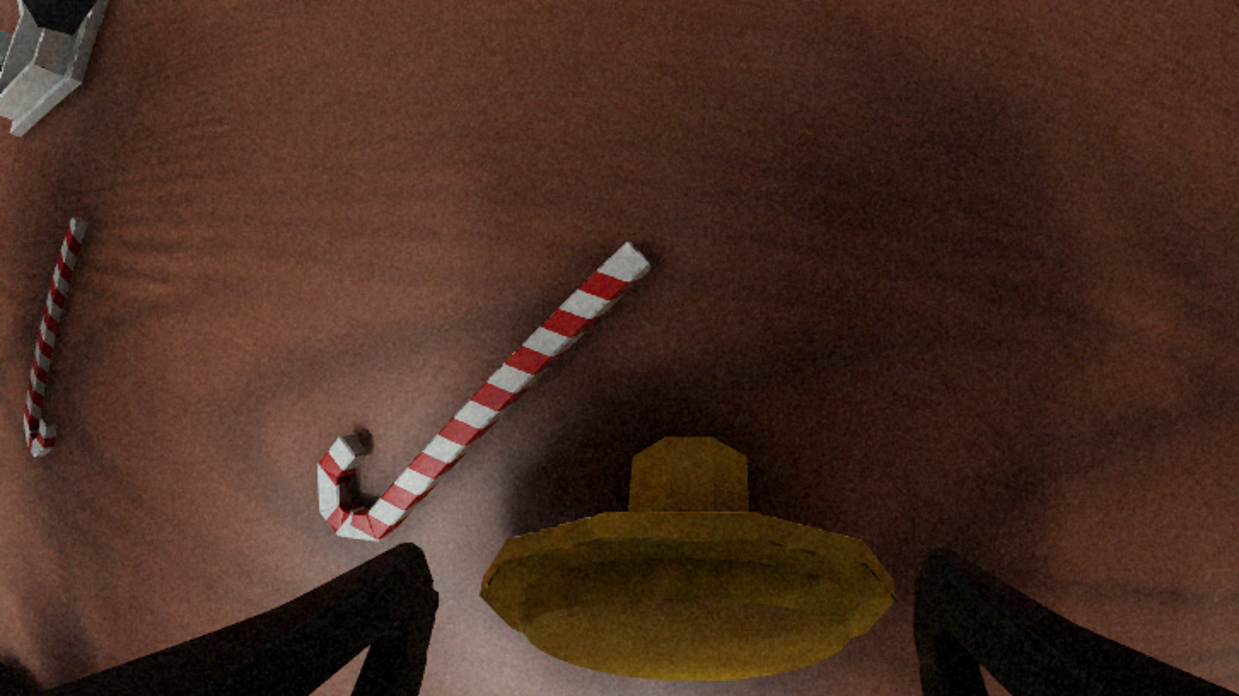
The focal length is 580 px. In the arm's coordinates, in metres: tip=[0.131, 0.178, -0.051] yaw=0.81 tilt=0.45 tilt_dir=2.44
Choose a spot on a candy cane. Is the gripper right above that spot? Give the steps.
Candy cane: pixel (463, 423)
Spot straight below the gripper: (672, 570)
Gap right in the image: about -0.046 m
Gap up in the image: about 0.025 m
Image right, in the arm's axes = (cos(yaw), sin(yaw)) = (cos(0.81), sin(0.81)) = (0.689, 0.724)
Image up, in the arm's axes = (-sin(yaw), cos(yaw)) = (-0.724, 0.689)
Move = gap right * image right + gap up * image up = -0.046 * (0.689, 0.724) + 0.025 * (-0.724, 0.689) = (-0.050, -0.016) m
Goal = tip + move = (0.131, 0.178) + (-0.050, -0.016) = (0.081, 0.162) m
Length of the move = sqrt((-0.050)^2 + (-0.016)^2) = 0.052 m
Lined up (within 0.02 m)? 0.052 >= 0.02, so no
